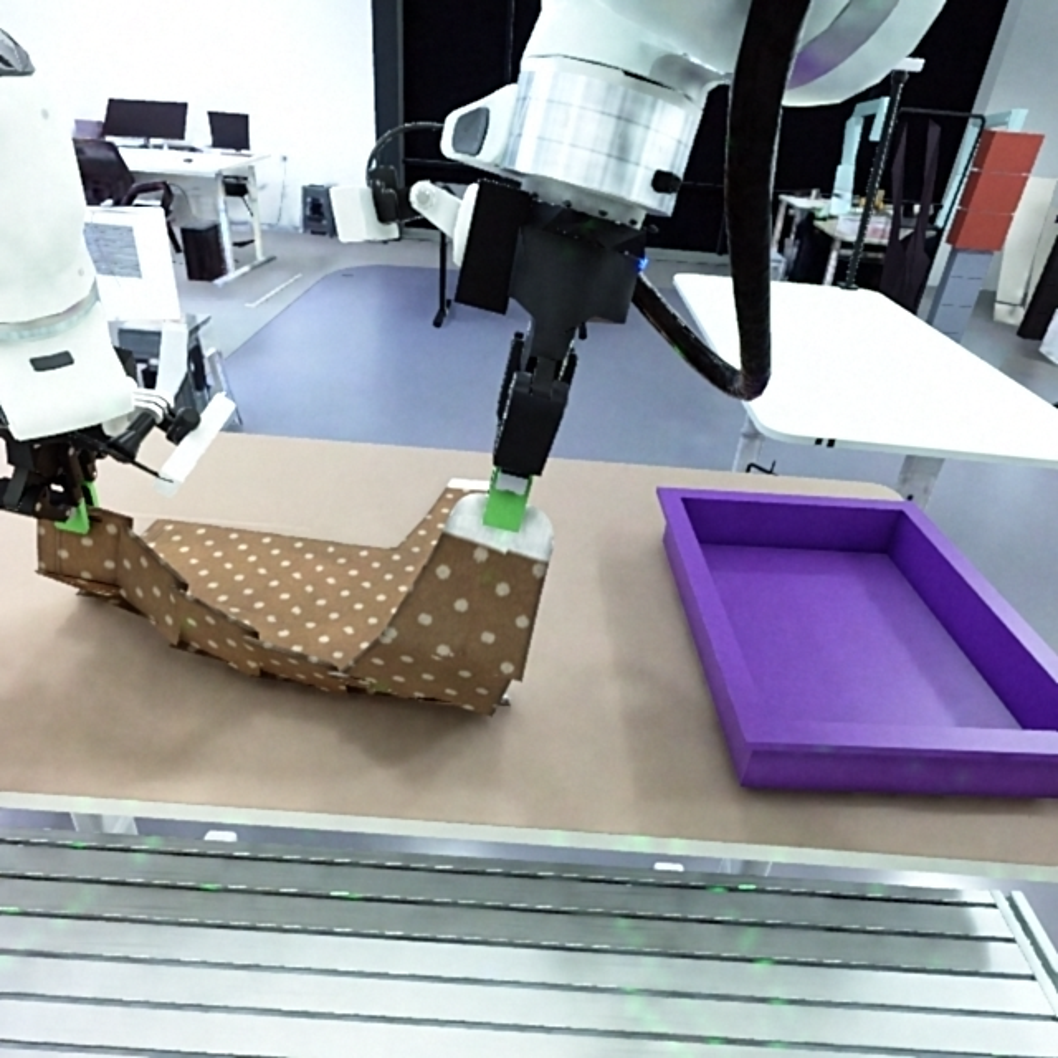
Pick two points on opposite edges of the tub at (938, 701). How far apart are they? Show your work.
Physical size ≈ 29.9 cm
Edges: (693, 636), (1052, 649)
Size in the image = √((1052 − 693)² + (649 − 636)²) = 359 px
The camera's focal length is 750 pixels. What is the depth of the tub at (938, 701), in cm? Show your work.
Distance = focal length × physical size ÷ size in the image = 750 × 29.9 ÷ 359 = 62.5 cm
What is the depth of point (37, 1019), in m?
0.522
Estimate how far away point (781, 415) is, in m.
1.247
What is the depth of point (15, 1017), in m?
0.521
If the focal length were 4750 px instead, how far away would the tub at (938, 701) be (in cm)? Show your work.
Distance = focal length × physical size ÷ size in the image = 4750 × 29.9 ÷ 359 = 395.6 cm
